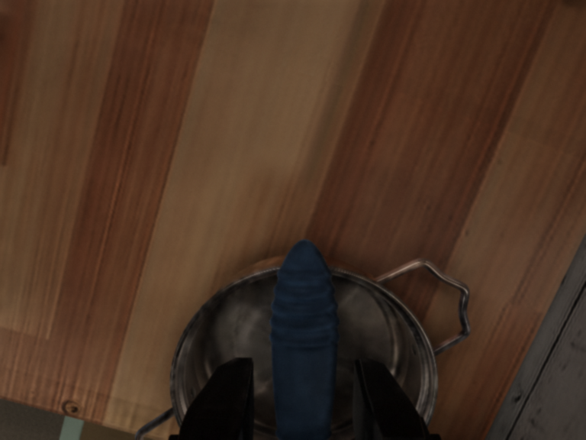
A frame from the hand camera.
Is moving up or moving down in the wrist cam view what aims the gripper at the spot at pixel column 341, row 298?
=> up
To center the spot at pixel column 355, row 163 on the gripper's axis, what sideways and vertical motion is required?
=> 21 mm to the right, then 73 mm up
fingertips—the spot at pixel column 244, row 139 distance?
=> 93 mm
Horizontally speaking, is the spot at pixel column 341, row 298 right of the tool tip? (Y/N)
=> Y
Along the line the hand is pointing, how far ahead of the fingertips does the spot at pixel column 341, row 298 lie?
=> 34 mm
